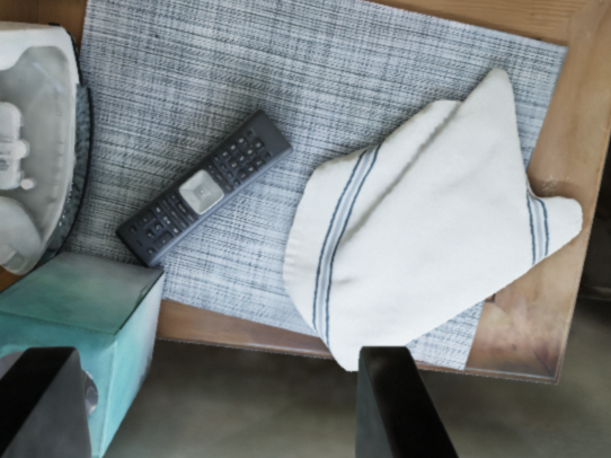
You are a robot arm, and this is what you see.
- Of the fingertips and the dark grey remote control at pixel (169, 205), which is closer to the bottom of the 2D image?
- the fingertips
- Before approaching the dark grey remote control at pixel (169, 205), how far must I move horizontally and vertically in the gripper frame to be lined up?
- left by 9.4 centimetres / down by 8.3 centimetres
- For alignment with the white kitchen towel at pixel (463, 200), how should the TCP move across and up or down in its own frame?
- right by 18.7 centimetres / down by 7.9 centimetres
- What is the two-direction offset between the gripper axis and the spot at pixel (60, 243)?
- left by 20.8 centimetres / down by 12.6 centimetres
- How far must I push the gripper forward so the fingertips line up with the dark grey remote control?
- 36.5 centimetres
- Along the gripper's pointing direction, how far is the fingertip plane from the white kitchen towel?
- 36.9 centimetres
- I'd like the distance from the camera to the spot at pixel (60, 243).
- 47.0 centimetres
